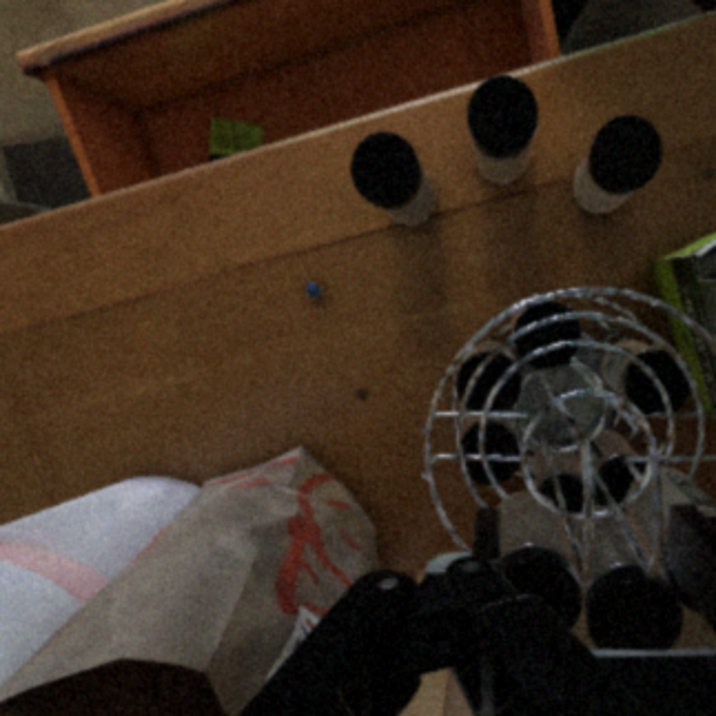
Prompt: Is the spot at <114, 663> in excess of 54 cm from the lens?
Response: No.

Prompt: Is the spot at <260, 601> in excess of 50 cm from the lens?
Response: No.

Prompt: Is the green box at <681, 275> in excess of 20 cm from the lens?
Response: Yes.

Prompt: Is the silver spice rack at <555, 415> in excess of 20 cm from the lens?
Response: Yes.

